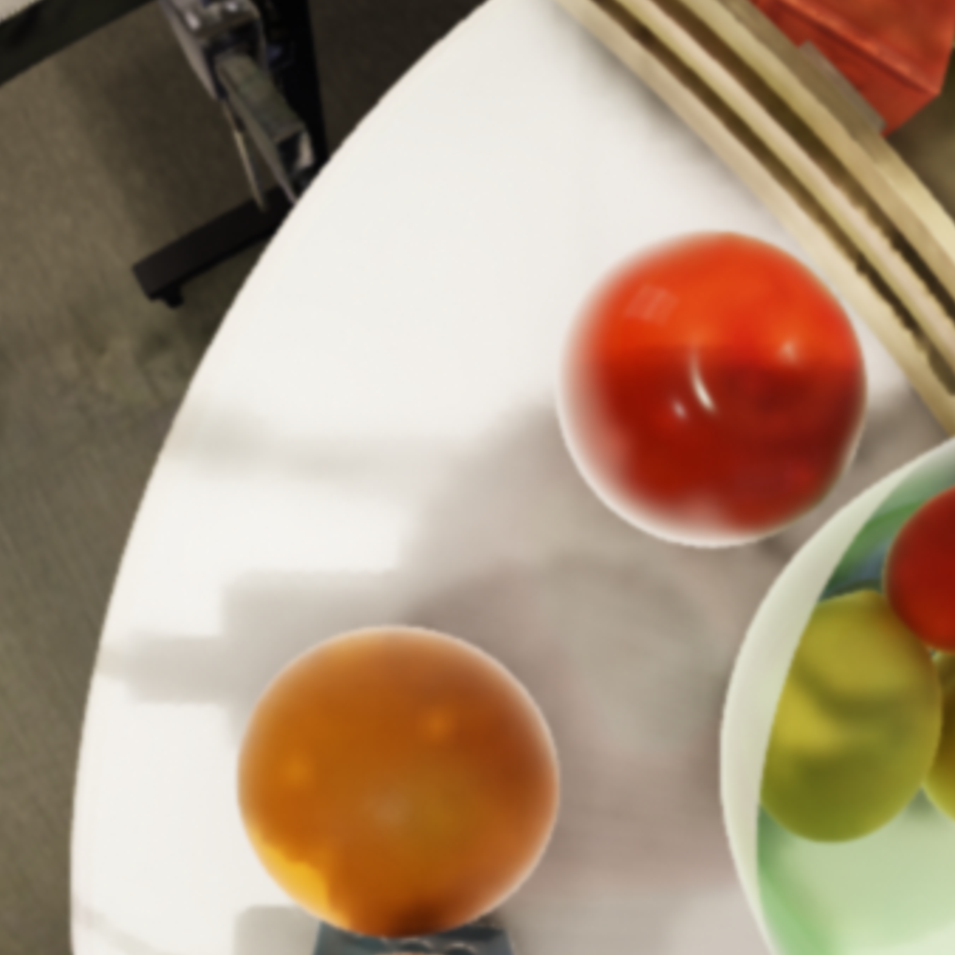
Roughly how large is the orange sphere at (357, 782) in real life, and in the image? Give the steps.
True size ≈ 6.8 cm
Opposite edges: (235, 782), (558, 782)
Apparent size = 558 - 235 = 323 px
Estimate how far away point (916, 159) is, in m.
0.23
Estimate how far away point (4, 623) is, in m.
1.28
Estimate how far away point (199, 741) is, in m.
0.22
